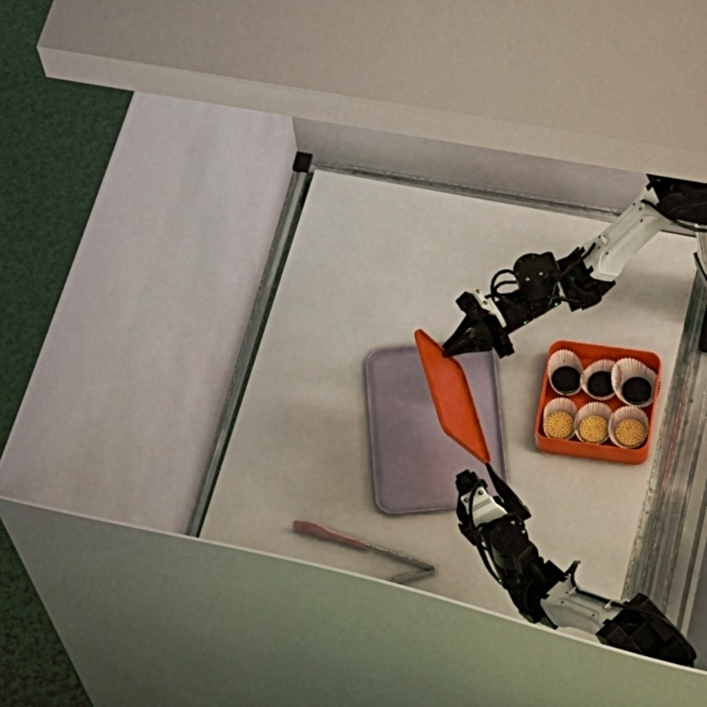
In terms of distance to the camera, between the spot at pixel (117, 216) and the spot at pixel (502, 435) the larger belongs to the spot at pixel (502, 435).
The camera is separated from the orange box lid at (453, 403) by 4.18 m.
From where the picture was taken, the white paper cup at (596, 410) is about 4.39 m away.
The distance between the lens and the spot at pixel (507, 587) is 3.94 m.
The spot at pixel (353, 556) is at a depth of 4.32 m.
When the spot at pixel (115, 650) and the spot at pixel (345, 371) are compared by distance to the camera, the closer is the spot at pixel (115, 650).
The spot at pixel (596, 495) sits 4.33 m from the camera.
